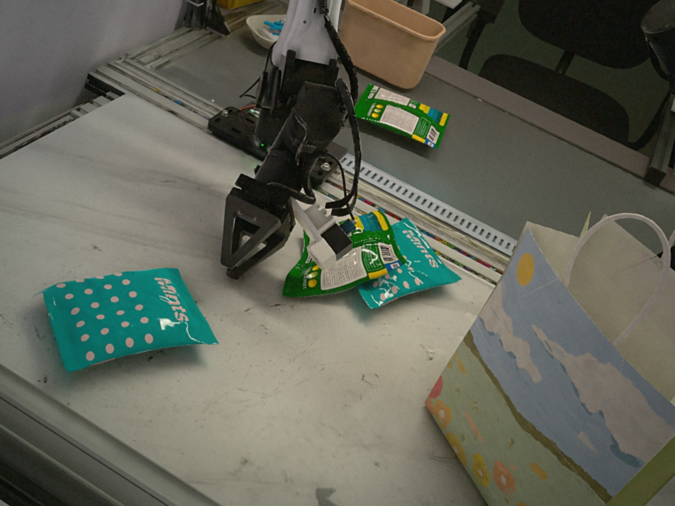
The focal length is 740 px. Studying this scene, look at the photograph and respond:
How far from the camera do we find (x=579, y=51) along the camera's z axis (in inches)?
91.68

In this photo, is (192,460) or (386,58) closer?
(192,460)

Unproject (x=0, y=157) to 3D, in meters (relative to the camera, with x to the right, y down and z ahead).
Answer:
(-0.450, -0.127, 0.993)

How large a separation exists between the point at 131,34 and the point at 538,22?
59.64 inches

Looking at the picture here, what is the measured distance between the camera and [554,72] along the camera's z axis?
2.401 m

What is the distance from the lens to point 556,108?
220.4cm

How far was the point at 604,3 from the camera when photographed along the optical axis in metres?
2.250

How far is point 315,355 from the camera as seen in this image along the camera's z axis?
84.9cm

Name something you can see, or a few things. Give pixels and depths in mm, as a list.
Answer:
- green snack bag (391, 111): 1260 mm
- teal snack bag (171, 319): 780 mm

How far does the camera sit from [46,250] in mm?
858

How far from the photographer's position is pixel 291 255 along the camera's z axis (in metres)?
0.965

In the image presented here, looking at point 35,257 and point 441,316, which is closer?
point 35,257

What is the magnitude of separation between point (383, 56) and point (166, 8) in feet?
1.296

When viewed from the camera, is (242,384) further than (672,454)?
Yes

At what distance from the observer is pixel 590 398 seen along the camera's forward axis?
609 mm

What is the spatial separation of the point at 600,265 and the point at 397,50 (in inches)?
29.38

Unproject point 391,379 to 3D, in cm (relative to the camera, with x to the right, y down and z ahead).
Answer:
(6.2, 14.5, 85.4)

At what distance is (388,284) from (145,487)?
2.259ft
